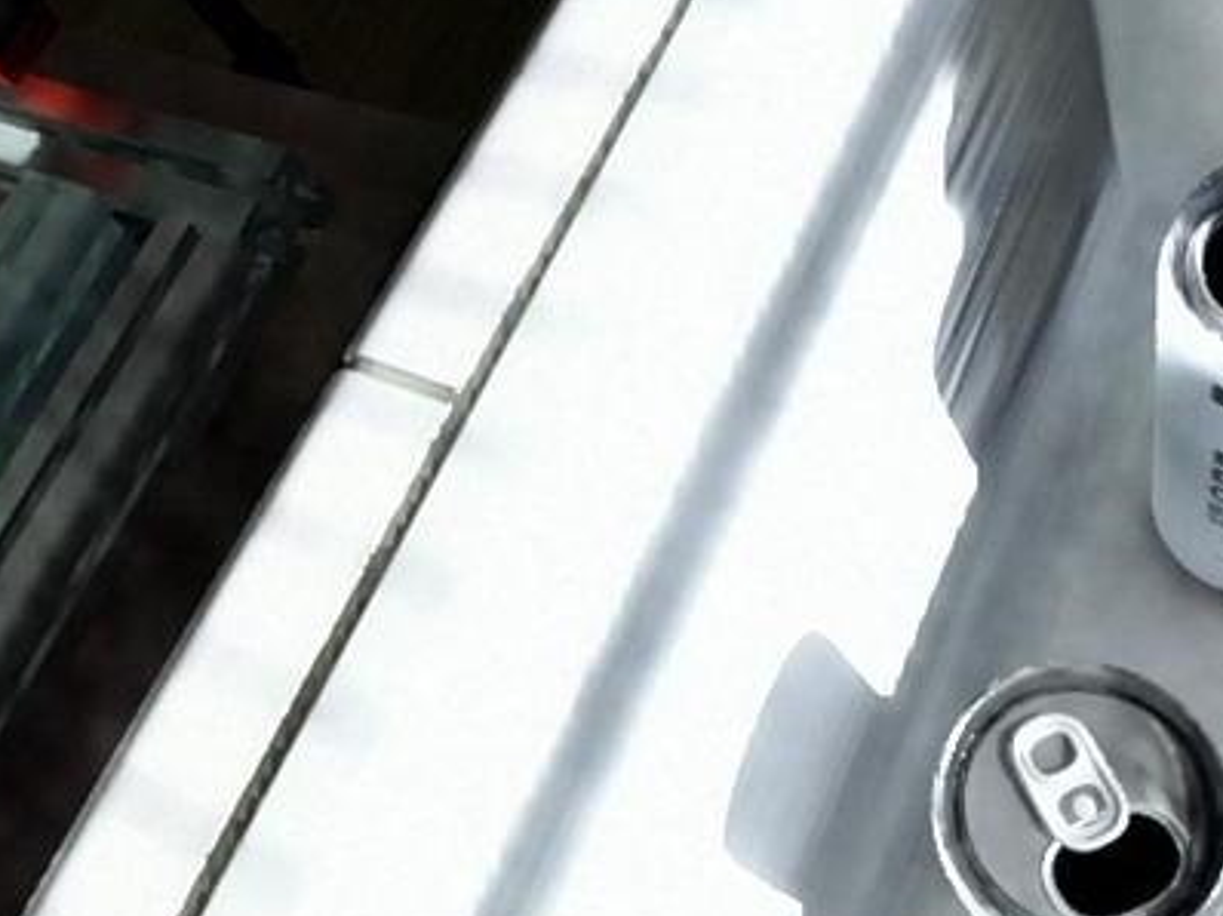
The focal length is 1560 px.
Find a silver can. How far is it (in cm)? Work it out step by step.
Position in the image: (1104, 899)
Opposite edges: (974, 915), (1219, 752)
Size in pixels = √((1219 − 974)² + (915 − 752)²) = 294 px
Physical size ≈ 5.5 cm
Depth = focal length × physical size / size in pixels = 1560 × 5.5 / 294 = 29.2 cm
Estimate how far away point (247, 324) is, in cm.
55.2
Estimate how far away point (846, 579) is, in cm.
36.8
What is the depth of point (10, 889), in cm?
49.2
